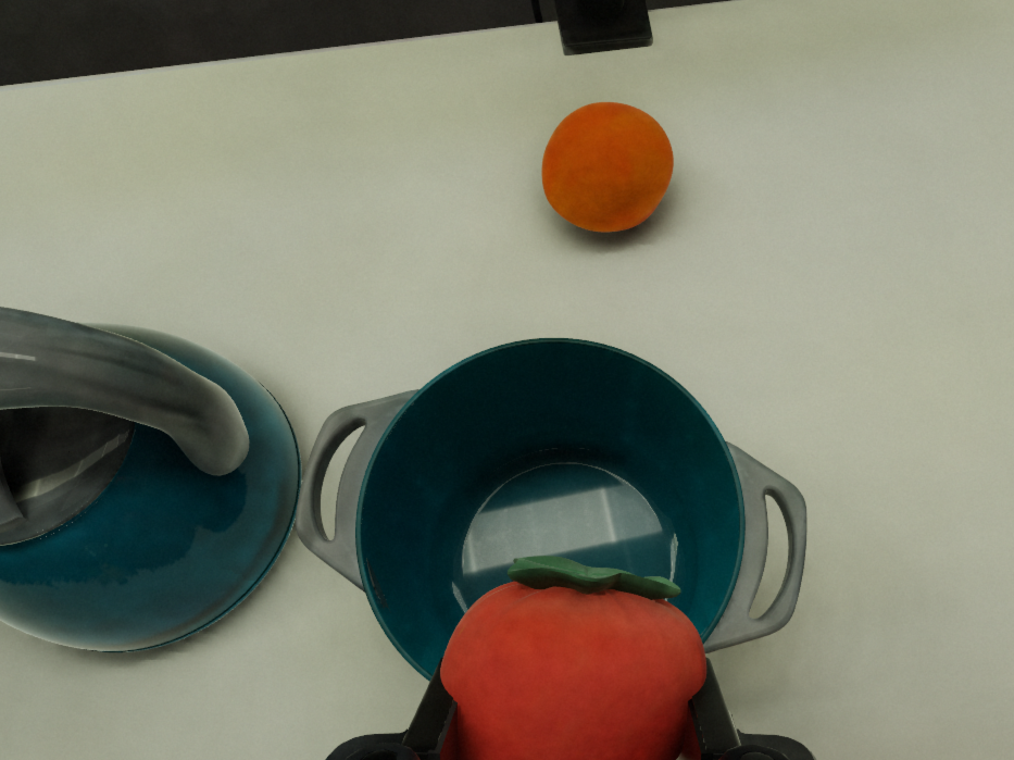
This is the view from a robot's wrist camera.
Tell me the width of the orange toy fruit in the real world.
0.05 metres

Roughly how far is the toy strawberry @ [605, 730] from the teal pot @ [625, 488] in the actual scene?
0.18 metres

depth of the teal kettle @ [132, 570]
0.24 metres

